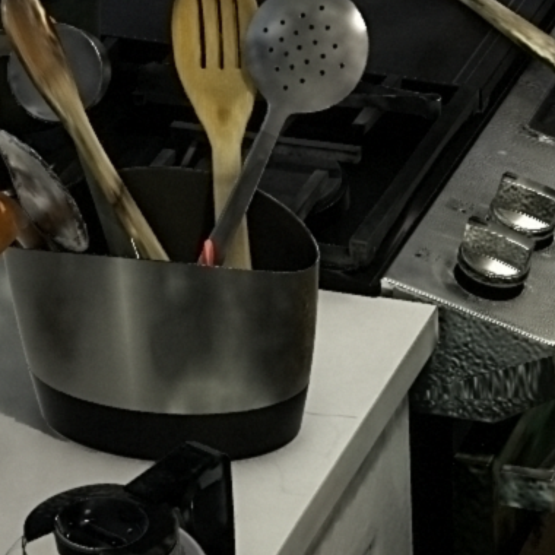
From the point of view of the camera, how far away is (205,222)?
225.9cm

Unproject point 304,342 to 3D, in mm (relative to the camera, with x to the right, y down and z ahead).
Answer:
(17, 42, 2200)

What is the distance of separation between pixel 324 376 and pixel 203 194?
0.527 feet

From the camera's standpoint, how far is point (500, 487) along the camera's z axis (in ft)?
8.05

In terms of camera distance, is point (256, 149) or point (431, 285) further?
point (431, 285)

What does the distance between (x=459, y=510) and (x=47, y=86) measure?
19.34 inches

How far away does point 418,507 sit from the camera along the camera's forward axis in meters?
2.50

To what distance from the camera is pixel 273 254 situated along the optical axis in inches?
88.23

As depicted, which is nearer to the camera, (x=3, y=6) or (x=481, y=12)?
(x=3, y=6)

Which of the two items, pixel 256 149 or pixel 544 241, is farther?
pixel 544 241

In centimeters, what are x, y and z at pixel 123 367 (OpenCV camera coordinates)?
(-9.9, 5.7, 219.6)

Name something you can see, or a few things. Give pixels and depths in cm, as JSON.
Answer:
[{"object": "metal skimmer", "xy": [352, 22], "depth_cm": 219.3}, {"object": "cast iron grate", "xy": [393, 200], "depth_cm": 245.3}, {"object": "range knob", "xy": [488, 263], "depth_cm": 240.3}, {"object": "wooden spoon", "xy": [29, 50], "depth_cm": 220.5}, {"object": "light wooden spatula", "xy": [548, 50], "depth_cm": 264.1}]

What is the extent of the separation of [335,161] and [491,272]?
8.80 inches

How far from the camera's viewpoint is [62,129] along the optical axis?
266.4 cm

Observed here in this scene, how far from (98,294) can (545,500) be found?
43.6cm

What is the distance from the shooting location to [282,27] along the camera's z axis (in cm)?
220.3

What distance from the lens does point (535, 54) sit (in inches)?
103.98

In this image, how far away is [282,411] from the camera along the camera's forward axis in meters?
2.22
